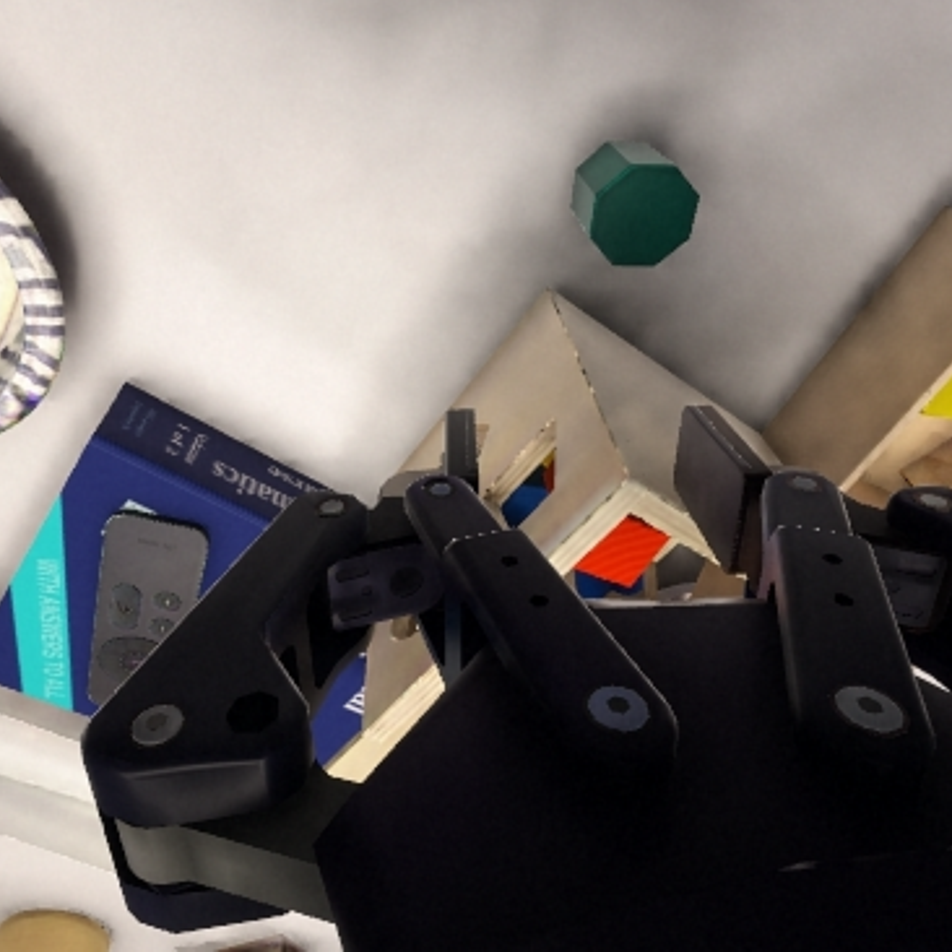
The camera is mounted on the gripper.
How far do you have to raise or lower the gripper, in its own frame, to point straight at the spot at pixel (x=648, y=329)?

It's 2.0 cm down in the gripper's frame.

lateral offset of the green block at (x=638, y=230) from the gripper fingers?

3.9 cm to the right, roughly.

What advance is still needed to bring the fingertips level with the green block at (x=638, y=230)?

11.3 cm forward.

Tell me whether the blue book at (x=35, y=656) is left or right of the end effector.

I'm going with left.

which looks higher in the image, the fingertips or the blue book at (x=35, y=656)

In the image, the fingertips appear higher than the blue book at (x=35, y=656).

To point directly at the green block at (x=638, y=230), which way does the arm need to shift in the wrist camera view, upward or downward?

Nudge it up.

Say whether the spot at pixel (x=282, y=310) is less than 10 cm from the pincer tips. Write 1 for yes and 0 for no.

0

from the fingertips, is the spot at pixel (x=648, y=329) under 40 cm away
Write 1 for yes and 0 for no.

1

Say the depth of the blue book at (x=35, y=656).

The depth is 36.6 cm.

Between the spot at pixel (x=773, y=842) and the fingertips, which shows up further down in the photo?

The spot at pixel (x=773, y=842) is further down in the photo.

